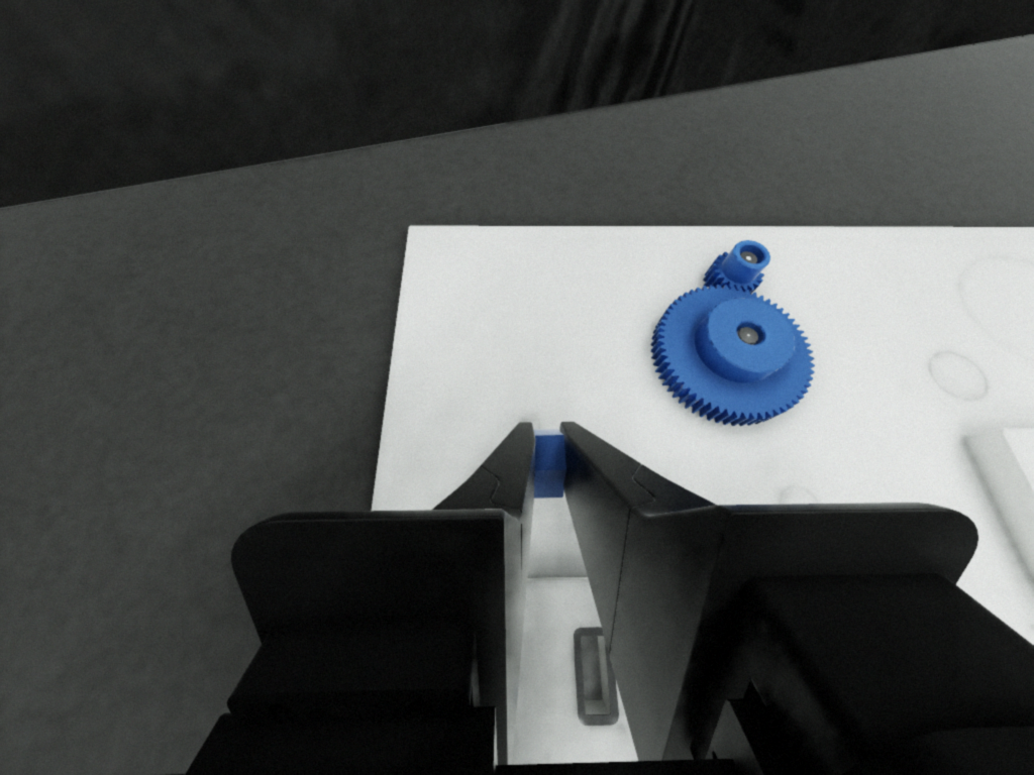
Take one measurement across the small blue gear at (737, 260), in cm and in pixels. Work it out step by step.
True size ≈ 1.8 cm
Edges: (734, 285), (741, 241)
Size in pixels = √((741 - 734)² + (285 - 241)²) = 45 px
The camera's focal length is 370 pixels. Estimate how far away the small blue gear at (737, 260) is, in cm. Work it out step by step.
Distance from the camera = focal length · true size / size in pixels = 370 · 1.8 / 45 = 14.8 cm
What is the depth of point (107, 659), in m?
0.122
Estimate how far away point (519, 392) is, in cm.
15.4
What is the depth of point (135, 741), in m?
0.114
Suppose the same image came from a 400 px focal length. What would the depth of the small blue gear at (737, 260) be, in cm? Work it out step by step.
Distance from the camera = focal length · true size / size in pixels = 400 · 1.8 / 45 = 16.0 cm
